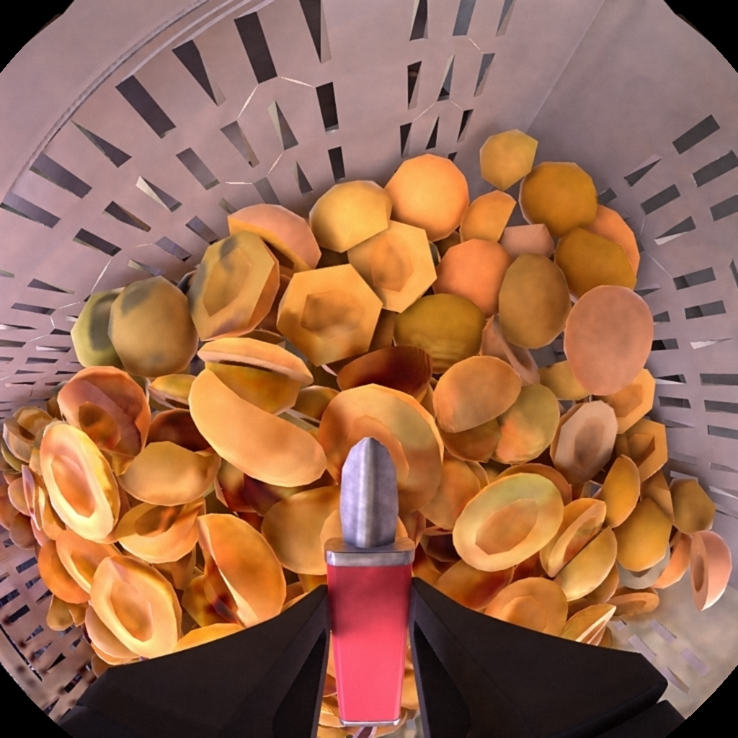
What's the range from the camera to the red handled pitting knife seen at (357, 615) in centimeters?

7.6 cm

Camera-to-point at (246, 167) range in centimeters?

10.5 cm

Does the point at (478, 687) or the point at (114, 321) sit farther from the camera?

the point at (114, 321)

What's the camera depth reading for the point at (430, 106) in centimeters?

10.9 cm

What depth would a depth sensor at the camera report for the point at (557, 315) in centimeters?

12.8 cm

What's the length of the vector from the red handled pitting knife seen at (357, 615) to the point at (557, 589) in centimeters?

9.2 cm

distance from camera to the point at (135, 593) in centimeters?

8.7 cm

